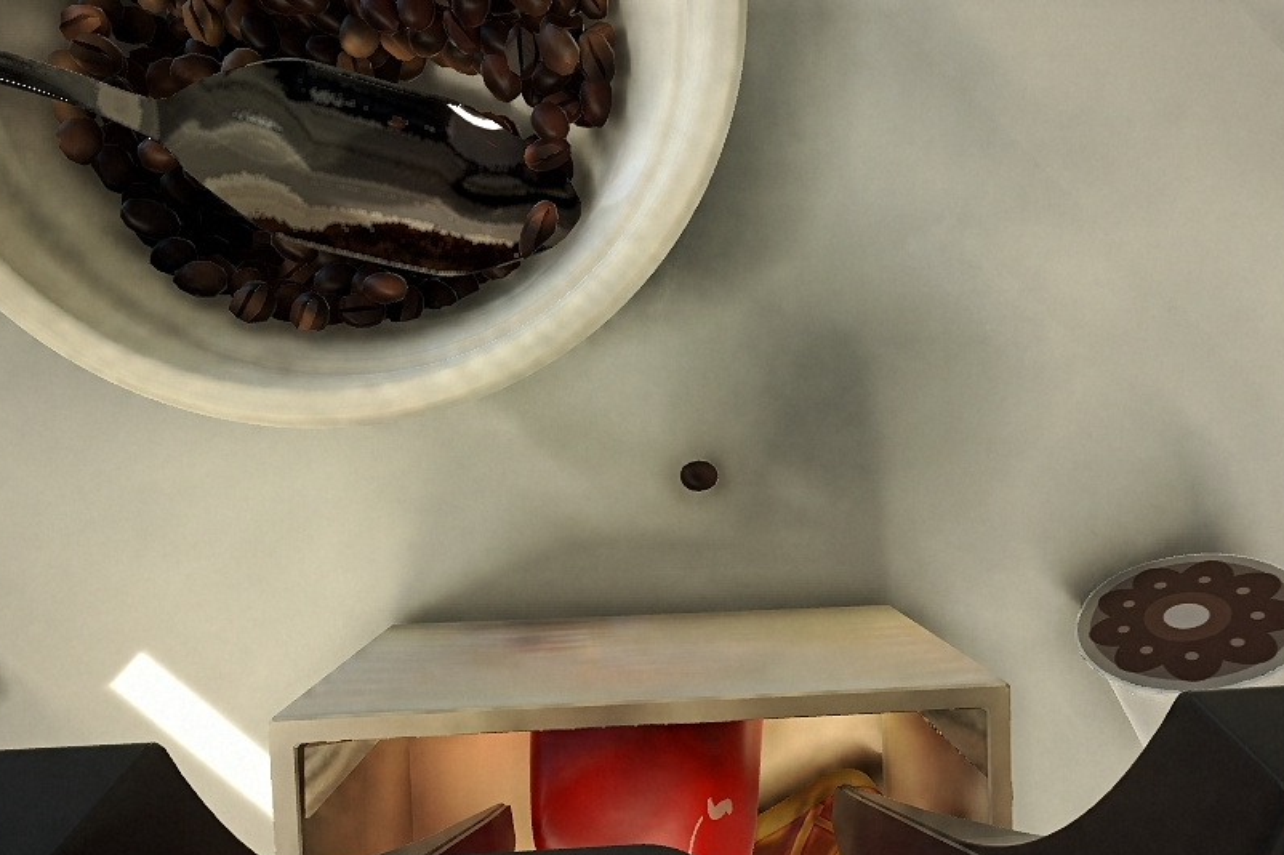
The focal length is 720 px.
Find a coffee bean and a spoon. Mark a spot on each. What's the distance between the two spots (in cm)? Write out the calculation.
Coffee bean: at (199, 56), depth ~ 15.2 cm
Spoon: at (314, 172), depth ~ 16.0 cm
Offset across the image ~ 2.9 cm
Depth offset = 16.0 - 15.2 = 0.8 cm
Straight-line distance = sqrt(offset across the image**2 + depth offset**2) = sqrt(2.9**2 + 0.8**2) = 3.0 cm
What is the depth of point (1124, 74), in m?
0.20
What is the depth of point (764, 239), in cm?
19.0
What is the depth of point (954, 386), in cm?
19.5
